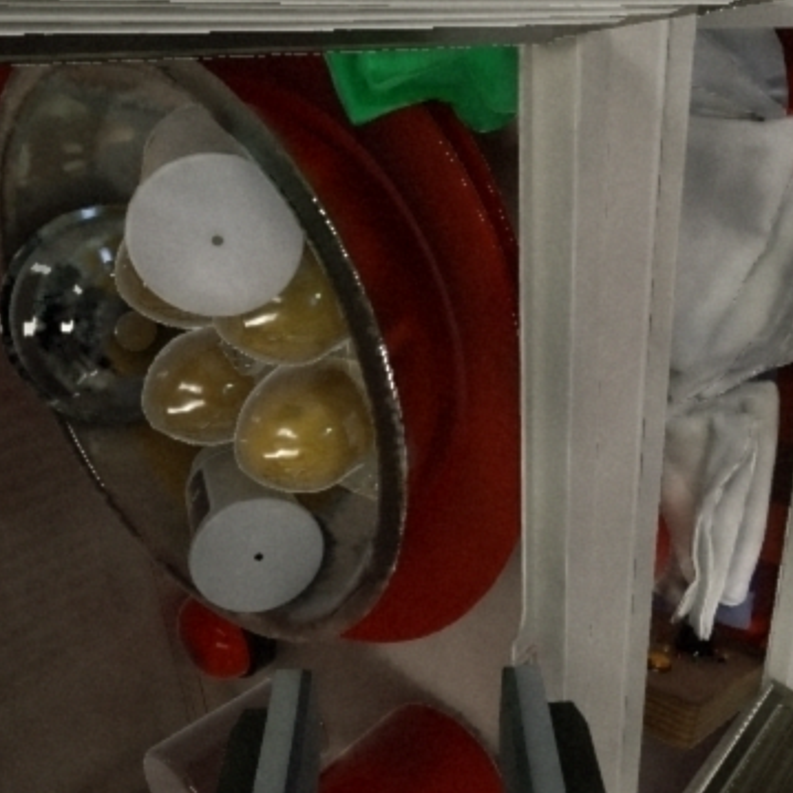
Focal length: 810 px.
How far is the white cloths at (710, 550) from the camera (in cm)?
49.8
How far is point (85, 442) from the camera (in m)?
0.330
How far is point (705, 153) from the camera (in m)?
0.389
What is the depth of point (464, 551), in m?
0.288
